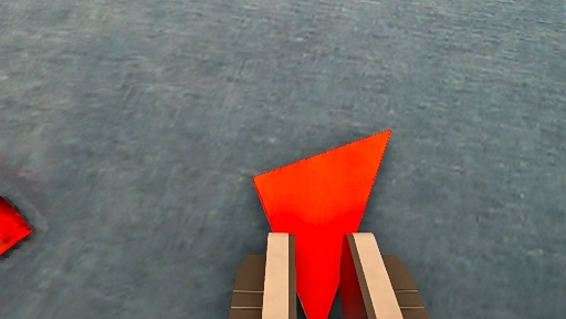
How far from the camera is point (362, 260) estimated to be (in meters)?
0.079

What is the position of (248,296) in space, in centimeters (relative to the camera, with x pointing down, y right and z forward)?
(2.9, -0.7, 7.5)

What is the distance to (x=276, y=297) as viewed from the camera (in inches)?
2.76

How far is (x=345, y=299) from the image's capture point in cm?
8.8

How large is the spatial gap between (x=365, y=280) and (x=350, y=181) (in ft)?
0.129

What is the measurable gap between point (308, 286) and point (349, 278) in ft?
0.054

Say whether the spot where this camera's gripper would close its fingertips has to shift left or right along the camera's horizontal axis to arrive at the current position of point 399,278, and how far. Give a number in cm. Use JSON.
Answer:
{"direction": "right", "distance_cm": 1.7}

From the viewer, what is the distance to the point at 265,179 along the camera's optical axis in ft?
0.356

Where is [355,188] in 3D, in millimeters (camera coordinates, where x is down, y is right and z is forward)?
(9, 22, 107)

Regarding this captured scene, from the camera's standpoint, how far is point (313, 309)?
0.305 ft

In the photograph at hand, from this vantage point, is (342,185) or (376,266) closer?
(376,266)

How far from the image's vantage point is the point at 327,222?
10.3 cm

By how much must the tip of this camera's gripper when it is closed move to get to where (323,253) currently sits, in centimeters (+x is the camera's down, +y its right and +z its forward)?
(-0.4, 0.2, 1.1)

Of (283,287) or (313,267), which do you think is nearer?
(283,287)

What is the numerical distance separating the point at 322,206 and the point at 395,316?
0.042 metres

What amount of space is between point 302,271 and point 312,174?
0.097 feet

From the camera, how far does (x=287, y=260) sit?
0.258 ft

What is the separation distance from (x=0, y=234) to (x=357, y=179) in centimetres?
11.1

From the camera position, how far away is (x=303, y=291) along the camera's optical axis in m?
0.095

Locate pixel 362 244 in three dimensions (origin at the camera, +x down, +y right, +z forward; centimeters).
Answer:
(2.0, 1.9, 8.3)

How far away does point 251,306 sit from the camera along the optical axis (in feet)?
0.240

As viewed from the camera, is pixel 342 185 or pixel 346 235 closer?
pixel 346 235

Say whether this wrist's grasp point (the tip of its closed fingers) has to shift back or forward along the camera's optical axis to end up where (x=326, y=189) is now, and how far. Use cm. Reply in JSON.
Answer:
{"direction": "forward", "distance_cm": 1.9}

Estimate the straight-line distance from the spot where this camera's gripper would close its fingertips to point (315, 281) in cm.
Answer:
0.9

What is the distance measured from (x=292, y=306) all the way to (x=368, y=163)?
0.056 m
